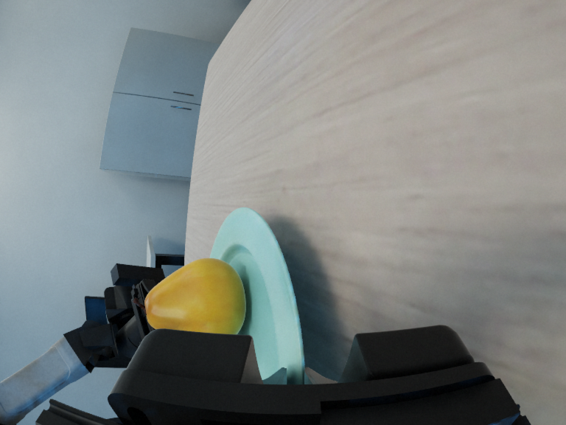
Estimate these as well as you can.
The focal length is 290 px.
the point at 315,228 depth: 21.0 cm
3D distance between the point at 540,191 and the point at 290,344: 13.7 cm
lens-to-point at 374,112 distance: 16.3 cm
